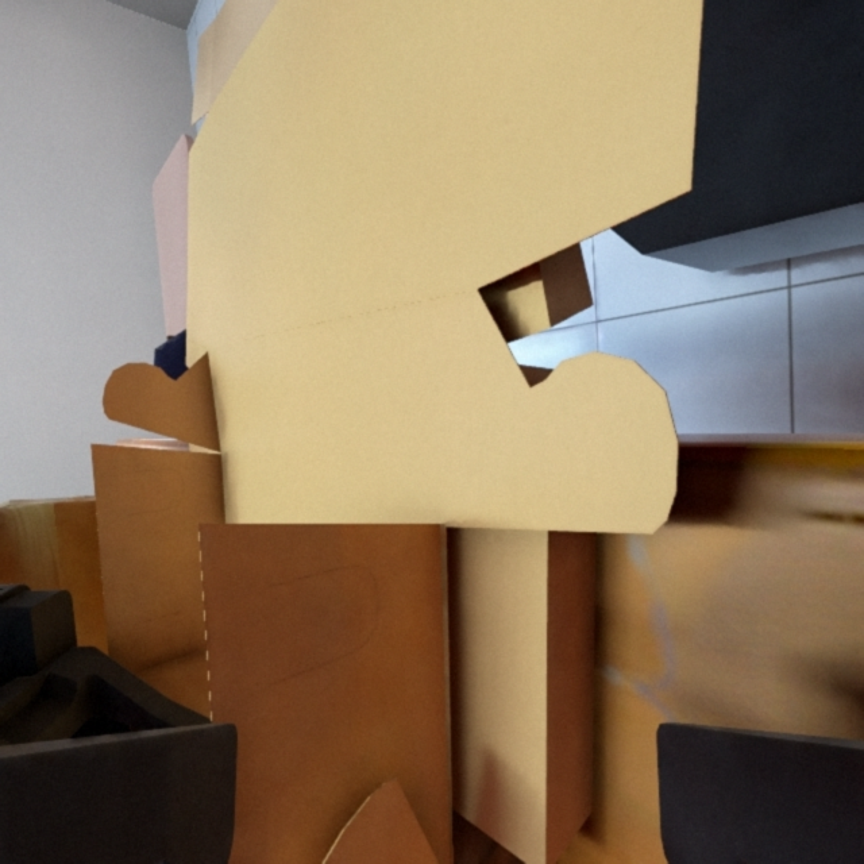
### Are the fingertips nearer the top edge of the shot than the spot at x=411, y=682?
No.

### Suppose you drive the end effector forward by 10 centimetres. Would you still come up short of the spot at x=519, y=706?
no

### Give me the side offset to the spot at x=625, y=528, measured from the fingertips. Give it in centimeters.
It's 2.8 centimetres to the right.

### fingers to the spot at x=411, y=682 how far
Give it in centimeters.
Roughly 5.3 centimetres.

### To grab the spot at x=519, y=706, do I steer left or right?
Right, judging by the image.

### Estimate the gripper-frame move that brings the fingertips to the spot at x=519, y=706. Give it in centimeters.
It's 1.6 centimetres to the right, 1.1 centimetres down and 4.7 centimetres forward in the gripper's frame.

